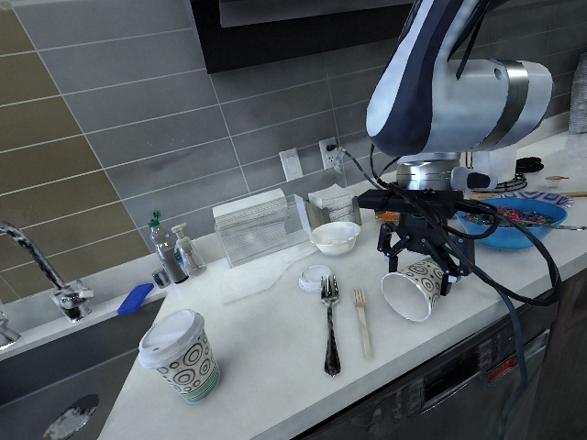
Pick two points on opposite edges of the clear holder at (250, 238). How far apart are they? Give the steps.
Actual size: about 30.7 cm
Opposite edges: (221, 246), (307, 214)
Size in the image = sqrt((307 - 221)^2 + (246 - 214)^2) = 92 px
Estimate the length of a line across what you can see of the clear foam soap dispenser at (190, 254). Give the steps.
Actual size: about 18.1 cm
Opposite edges: (178, 225), (199, 274)
Size in the image = sqrt((199 - 178)^2 + (274 - 225)^2) = 53 px
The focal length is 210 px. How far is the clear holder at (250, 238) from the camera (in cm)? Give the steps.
Distance = focal length * actual size / size in the image = 210 * 30.7 / 92 = 70.1 cm
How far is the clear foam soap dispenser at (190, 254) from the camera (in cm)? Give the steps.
Distance = focal length * actual size / size in the image = 210 * 18.1 / 53 = 71.7 cm
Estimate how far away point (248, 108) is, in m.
0.705
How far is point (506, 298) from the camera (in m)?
0.340
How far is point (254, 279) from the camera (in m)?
0.600
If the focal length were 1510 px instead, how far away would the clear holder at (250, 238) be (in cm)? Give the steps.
Distance = focal length * actual size / size in the image = 1510 * 30.7 / 92 = 503.9 cm
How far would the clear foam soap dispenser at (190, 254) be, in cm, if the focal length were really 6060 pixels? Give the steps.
Distance = focal length * actual size / size in the image = 6060 * 18.1 / 53 = 2069.5 cm
